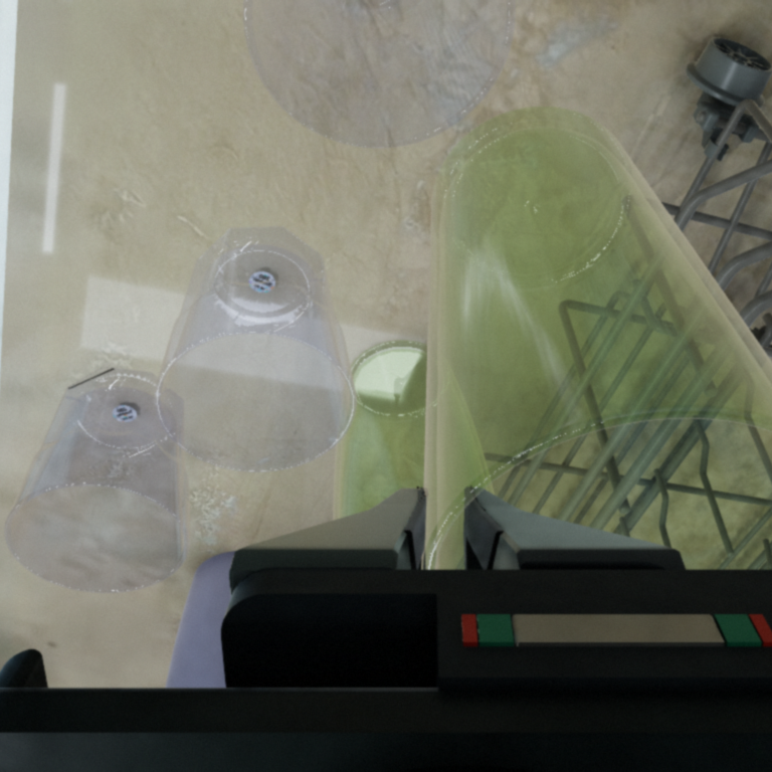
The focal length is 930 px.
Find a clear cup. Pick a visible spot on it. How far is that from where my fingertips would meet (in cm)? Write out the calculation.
Where the fingertips would meet: pixel (444, 511), depth: about 19.3 cm
Clear cup: pixel (217, 395), depth: about 42.7 cm
Forward = object depth - fingertip depth = 42.7 - 19.3 = 23.4 cm
Right of the fingertips: about -10.0 cm
Down from the fingertips: about -2.2 cm
Distance = sqrt(forward^2 + right^2 + down^2) = sqrt(23.4^2 + (-10.0)^2 + (-2.2)^2) = 25.5 cm
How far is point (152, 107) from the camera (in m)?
0.39
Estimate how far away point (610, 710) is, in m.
0.09
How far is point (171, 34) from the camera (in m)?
0.37
